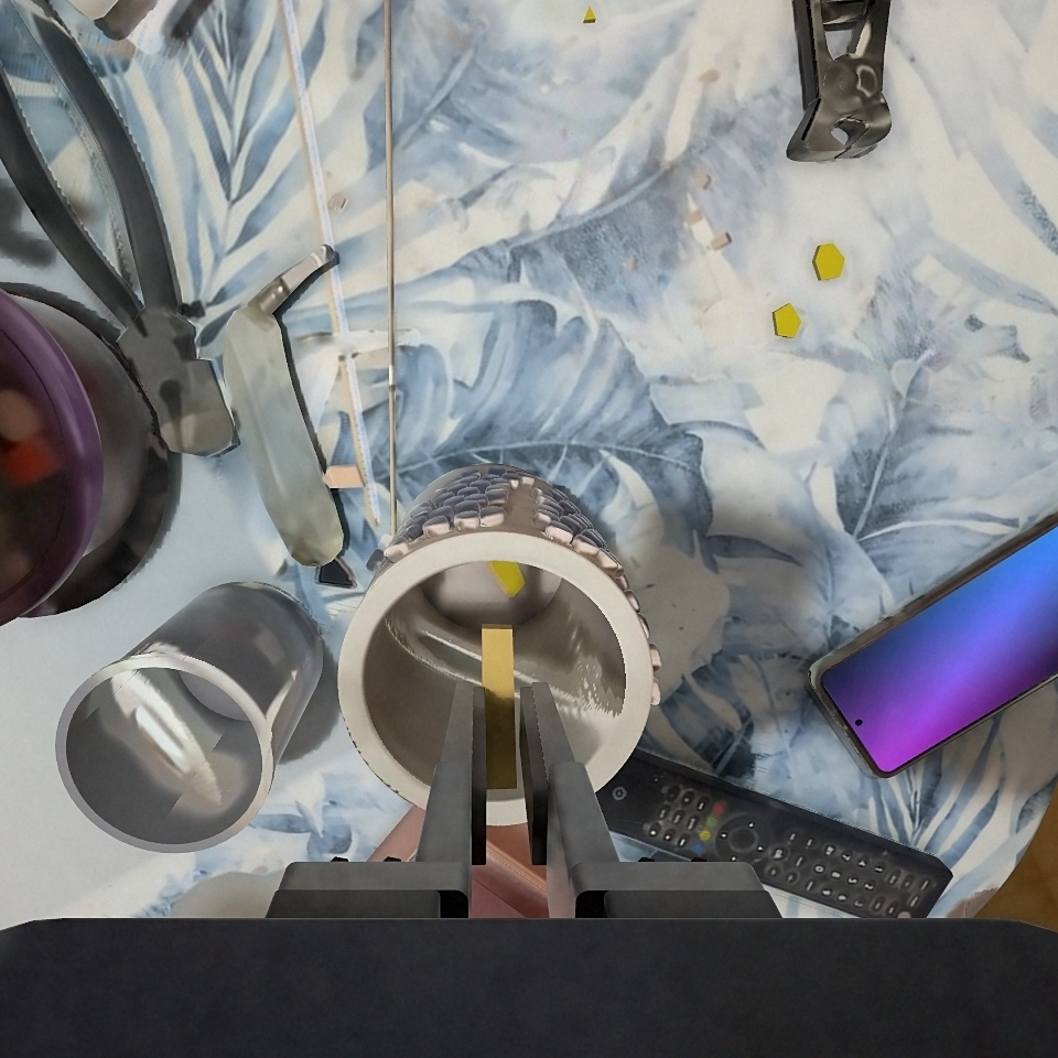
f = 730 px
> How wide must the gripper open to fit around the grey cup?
Around 7.9 centimetres
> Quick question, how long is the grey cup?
Around 12.0 centimetres
